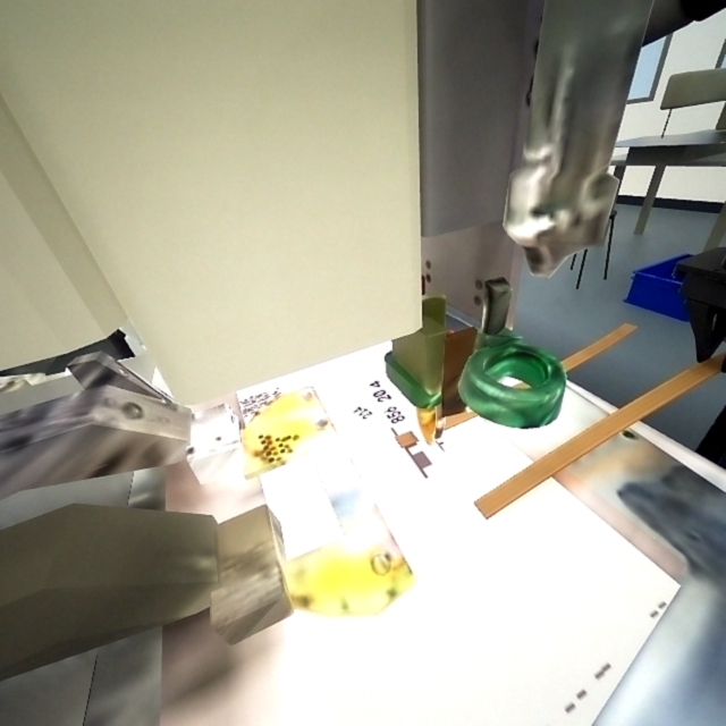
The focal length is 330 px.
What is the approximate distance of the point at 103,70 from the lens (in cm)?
9.6

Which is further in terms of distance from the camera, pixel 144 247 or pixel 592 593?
pixel 592 593

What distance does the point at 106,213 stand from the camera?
111mm

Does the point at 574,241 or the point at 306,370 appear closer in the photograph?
the point at 574,241

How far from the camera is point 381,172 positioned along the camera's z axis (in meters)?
0.140

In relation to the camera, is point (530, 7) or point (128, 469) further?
point (128, 469)

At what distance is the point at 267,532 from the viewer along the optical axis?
25.9 centimetres

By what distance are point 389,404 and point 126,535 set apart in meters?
0.281

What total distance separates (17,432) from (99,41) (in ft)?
1.128

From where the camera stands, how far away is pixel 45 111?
0.095 metres

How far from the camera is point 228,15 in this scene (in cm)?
10.0

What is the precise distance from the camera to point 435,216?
0.162 m

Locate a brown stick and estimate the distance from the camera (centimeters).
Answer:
(625, 329), 50.5 centimeters

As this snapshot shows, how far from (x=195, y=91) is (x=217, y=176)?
0.024 meters

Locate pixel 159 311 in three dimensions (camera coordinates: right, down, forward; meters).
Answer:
(-0.081, -0.021, 0.131)

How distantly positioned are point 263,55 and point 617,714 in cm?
35.1

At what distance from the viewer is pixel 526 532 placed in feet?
0.881

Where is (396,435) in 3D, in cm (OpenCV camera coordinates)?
(3.8, 8.1, 37.2)
